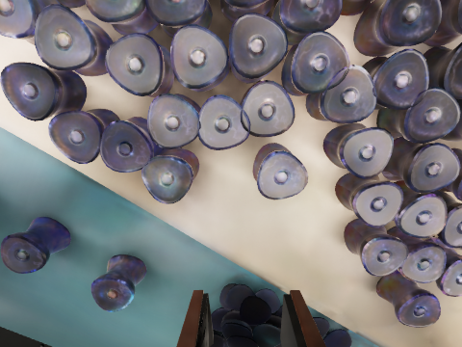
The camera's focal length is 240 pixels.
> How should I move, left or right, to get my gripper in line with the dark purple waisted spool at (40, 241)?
left
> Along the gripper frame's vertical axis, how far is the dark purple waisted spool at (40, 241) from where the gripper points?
up 2.2 cm
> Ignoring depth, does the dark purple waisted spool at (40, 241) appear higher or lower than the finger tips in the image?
higher
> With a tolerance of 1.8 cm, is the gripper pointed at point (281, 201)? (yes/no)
no
